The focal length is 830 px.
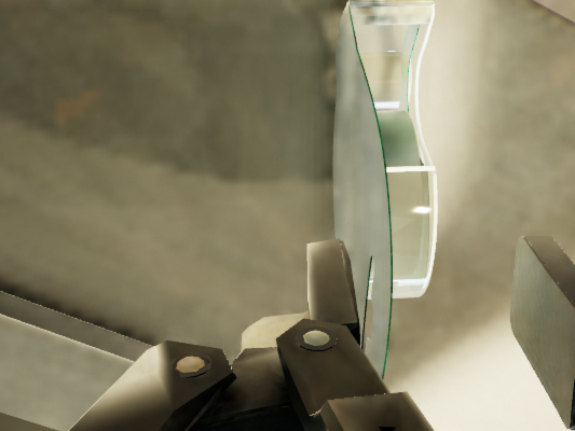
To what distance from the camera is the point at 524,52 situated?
0.860 ft

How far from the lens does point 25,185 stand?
11.18 inches

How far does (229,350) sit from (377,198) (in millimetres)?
161

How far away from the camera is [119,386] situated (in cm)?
11.3

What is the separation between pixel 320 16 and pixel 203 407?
166 mm

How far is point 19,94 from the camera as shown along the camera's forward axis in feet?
0.865

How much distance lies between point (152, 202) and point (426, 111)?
0.324 feet

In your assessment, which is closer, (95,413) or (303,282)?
(95,413)

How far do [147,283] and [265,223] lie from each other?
0.052 m

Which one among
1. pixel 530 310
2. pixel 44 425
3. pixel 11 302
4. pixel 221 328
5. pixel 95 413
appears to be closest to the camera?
pixel 95 413

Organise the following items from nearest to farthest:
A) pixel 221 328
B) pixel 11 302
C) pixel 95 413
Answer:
pixel 95 413, pixel 11 302, pixel 221 328

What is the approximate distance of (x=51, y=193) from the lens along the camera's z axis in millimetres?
286

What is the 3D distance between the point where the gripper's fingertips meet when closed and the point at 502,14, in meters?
0.118

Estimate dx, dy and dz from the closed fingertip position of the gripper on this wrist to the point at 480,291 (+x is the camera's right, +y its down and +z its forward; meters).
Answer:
(0.047, 0.017, 0.151)

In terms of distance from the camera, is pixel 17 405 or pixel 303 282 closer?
pixel 17 405

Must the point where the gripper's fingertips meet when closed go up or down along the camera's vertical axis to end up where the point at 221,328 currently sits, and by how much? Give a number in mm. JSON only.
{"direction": "down", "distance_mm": 31}

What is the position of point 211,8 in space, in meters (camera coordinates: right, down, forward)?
(-0.023, -0.062, 0.249)

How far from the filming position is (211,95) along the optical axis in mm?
267

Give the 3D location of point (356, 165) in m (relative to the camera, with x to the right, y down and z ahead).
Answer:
(0.018, -0.013, 0.213)

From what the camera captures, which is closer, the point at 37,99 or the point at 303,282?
the point at 37,99

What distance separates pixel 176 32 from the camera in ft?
0.832

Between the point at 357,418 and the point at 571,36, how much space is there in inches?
7.82

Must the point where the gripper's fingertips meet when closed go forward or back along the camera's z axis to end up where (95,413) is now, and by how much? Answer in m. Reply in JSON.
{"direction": "back", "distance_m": 0.064}

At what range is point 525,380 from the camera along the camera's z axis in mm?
354

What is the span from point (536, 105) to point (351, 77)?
8.9 cm

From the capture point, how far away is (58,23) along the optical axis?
250 mm

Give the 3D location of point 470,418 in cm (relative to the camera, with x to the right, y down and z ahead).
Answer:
(8.1, 9.0, 36.7)
